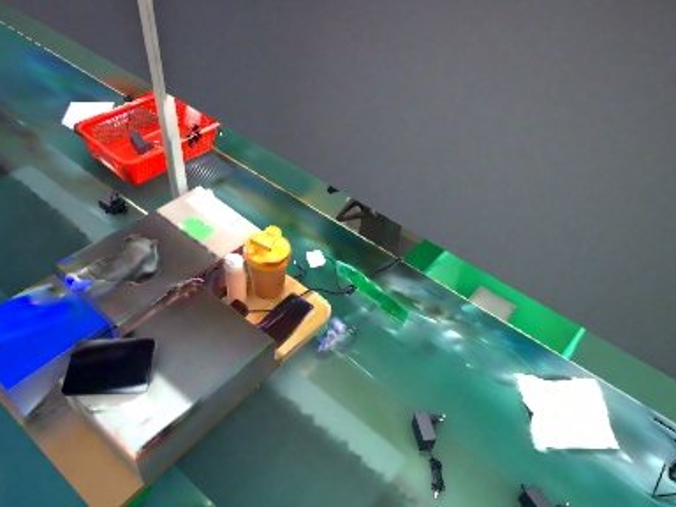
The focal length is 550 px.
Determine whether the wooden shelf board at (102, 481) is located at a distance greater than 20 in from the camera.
Yes.

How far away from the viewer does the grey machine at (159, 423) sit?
The grey machine at (159, 423) sits about 35.1 in away.

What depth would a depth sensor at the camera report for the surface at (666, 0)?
The camera is 20.2 in from the surface at (666, 0).

